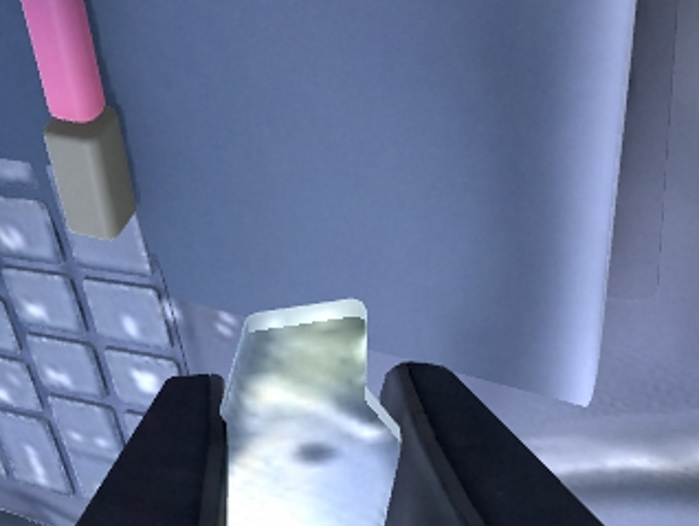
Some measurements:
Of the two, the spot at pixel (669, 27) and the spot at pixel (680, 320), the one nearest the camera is the spot at pixel (669, 27).
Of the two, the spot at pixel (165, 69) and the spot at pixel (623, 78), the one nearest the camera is the spot at pixel (623, 78).
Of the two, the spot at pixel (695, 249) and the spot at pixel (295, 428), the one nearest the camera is the spot at pixel (295, 428).
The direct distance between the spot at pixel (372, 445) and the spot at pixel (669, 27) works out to 83 millimetres.
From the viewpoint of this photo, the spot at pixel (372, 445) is 88 millimetres away.
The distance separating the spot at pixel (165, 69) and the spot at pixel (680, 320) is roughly 86 millimetres.
